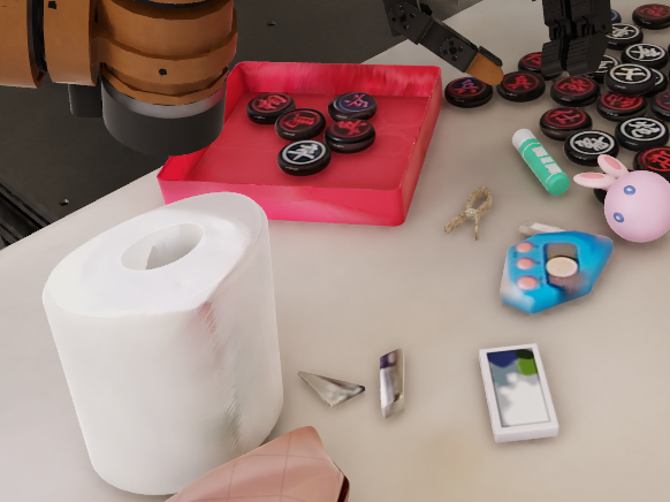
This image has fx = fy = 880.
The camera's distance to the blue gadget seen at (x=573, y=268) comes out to 57.8 centimeters.
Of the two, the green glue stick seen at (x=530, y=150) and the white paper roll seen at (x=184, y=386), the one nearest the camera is the white paper roll.
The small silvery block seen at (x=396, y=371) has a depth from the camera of 53.5 centimeters.
